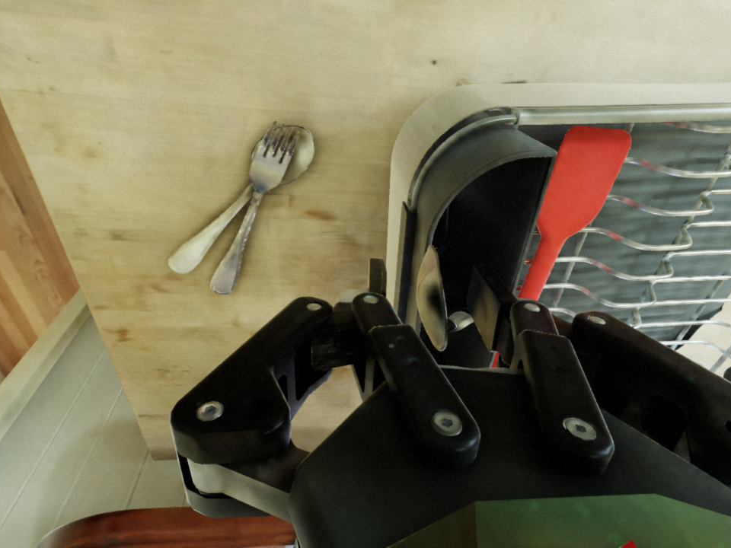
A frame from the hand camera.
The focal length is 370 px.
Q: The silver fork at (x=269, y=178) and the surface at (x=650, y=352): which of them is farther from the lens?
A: silver fork at (x=269, y=178)
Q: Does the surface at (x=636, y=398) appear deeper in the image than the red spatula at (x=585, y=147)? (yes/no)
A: no
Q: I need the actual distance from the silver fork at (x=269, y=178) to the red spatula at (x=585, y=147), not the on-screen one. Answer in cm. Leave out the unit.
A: 23.8
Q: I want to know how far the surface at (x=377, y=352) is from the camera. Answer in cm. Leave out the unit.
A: 9.6
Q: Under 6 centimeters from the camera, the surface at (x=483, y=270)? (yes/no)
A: no
